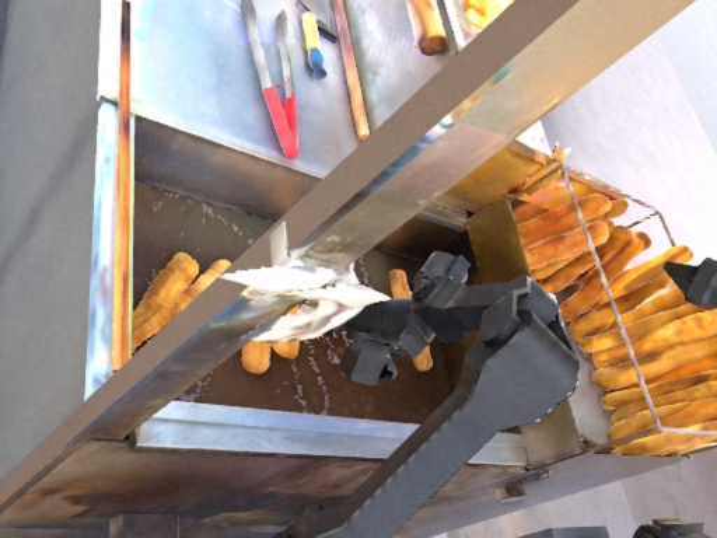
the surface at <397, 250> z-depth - 1331 millimetres
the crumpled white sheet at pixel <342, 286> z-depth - 449 millimetres
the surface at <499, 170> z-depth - 1222 millimetres
